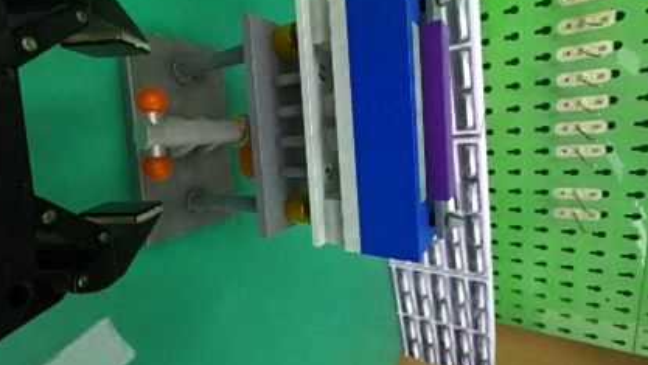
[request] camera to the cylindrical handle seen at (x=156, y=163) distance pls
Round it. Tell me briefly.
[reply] Approximately 0.16 meters.
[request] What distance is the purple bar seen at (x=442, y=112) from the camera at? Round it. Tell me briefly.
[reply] I'd say 0.16 meters.
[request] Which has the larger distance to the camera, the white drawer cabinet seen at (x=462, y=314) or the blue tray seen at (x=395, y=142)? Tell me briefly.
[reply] The white drawer cabinet.
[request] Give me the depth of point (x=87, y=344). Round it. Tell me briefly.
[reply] The depth is 0.23 meters.
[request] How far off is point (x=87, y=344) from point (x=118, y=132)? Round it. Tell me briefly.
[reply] Straight line: 0.16 meters.
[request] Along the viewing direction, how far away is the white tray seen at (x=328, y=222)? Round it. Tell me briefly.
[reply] I'd estimate 0.19 meters.
